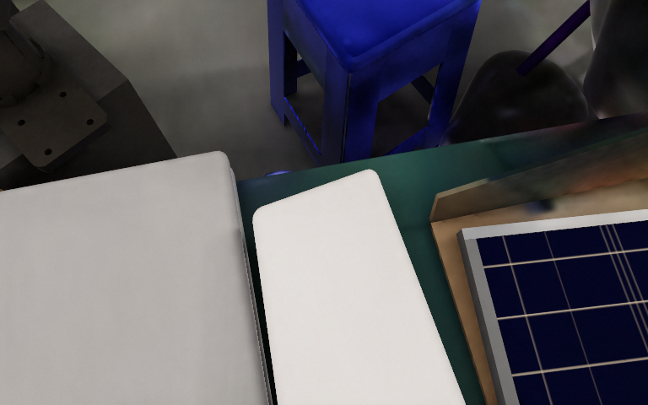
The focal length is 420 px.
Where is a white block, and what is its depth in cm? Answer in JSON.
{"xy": [380, 338], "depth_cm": 23.2}
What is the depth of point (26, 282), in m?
0.263
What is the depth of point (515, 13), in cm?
141.2
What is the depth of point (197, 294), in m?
0.262
